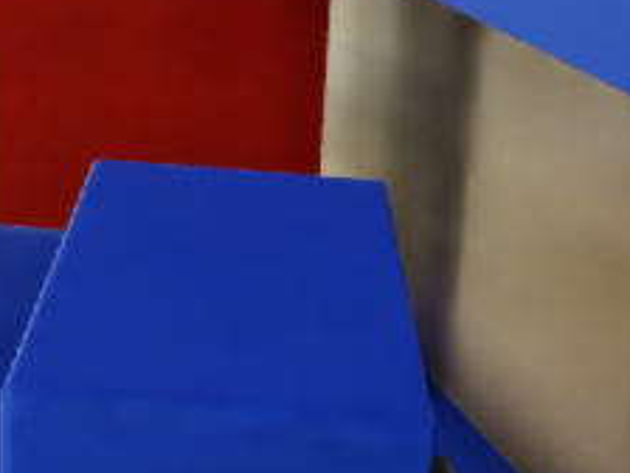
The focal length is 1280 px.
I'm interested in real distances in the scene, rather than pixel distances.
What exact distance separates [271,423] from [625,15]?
0.025 m

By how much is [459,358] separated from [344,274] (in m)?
0.093

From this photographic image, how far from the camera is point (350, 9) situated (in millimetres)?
176

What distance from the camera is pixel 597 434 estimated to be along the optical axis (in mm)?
137

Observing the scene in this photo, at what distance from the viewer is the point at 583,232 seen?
135 millimetres

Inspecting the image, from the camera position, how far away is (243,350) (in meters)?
0.061

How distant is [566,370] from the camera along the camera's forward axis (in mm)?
141

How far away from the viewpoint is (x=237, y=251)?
0.234 feet

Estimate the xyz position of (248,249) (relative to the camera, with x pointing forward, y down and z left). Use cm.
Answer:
(7.2, 0.1, 0.4)

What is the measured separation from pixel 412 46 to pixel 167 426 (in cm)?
11.2

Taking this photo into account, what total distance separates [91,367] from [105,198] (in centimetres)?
2.1

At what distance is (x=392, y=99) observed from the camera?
168mm

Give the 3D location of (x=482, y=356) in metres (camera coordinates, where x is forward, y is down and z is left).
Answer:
(0.156, 0.014, -0.019)

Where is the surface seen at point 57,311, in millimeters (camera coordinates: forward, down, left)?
(62, 4, 13)

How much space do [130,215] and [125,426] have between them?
0.021 m

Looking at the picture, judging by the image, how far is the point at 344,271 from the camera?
70 millimetres

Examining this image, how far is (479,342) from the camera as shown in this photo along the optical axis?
0.512 ft

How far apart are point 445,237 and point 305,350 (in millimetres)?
100
